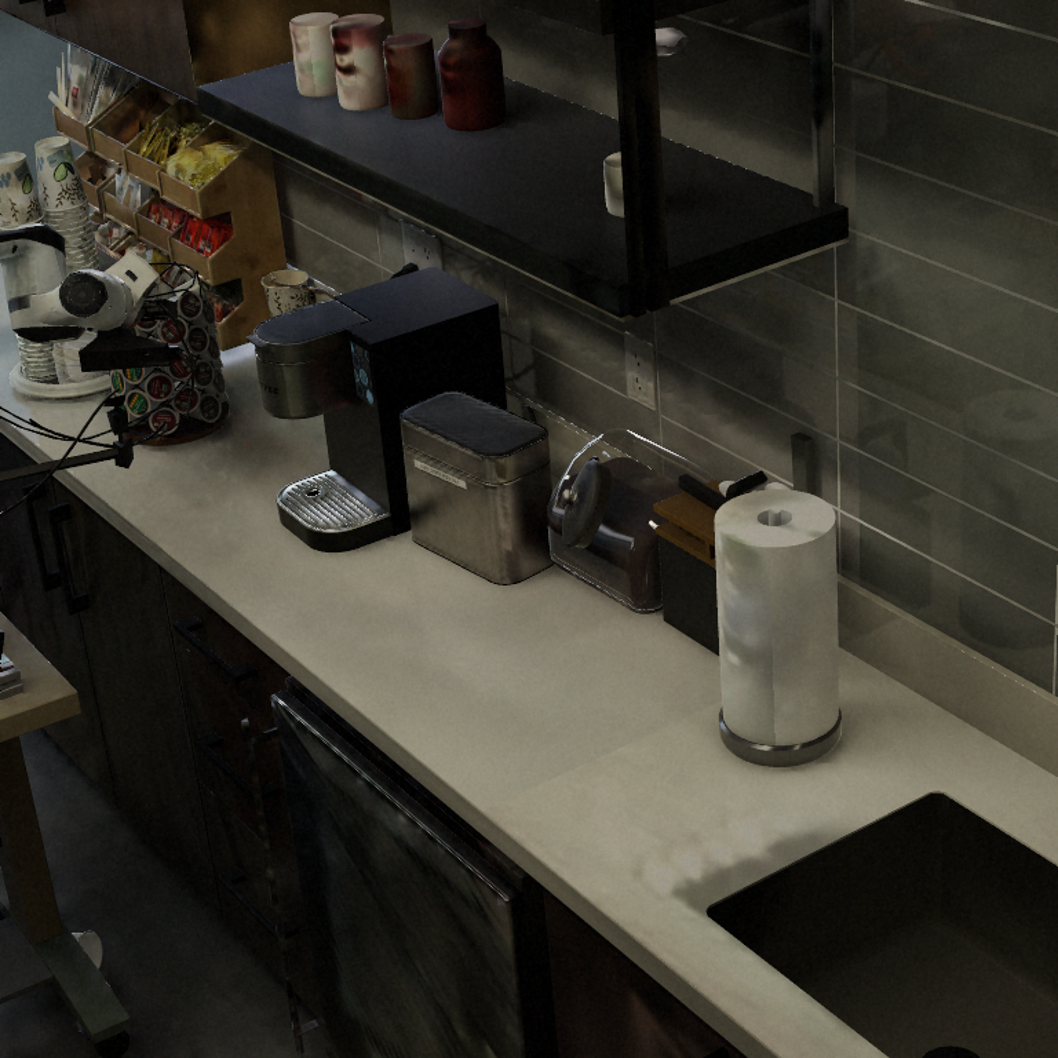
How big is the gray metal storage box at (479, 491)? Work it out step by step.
Actual size: about 29.0 cm
Endpoints: (470, 395), (489, 582)
Size in pixels = sqrt((489 - 470)^2 + (582 - 395)^2) = 188 px
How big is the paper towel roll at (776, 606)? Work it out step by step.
Actual size: about 32.6 cm
Endpoints: (774, 489), (780, 745)
Size in pixels = sqrt((780 - 774)^2 + (745 - 489)^2) = 256 px
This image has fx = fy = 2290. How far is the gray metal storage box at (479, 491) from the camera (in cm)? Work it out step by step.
Distance = focal length * actual size / size in pixels = 2290 * 29.0 / 188 = 353.2 cm
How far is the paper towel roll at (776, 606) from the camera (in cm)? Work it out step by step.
Distance = focal length * actual size / size in pixels = 2290 * 32.6 / 256 = 291.6 cm
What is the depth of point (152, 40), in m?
3.656
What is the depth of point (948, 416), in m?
2.836
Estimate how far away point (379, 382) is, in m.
3.436
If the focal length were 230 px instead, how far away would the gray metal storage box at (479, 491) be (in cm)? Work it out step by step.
Distance = focal length * actual size / size in pixels = 230 * 29.0 / 188 = 35.5 cm
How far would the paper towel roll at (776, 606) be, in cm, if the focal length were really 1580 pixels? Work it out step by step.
Distance = focal length * actual size / size in pixels = 1580 * 32.6 / 256 = 201.2 cm
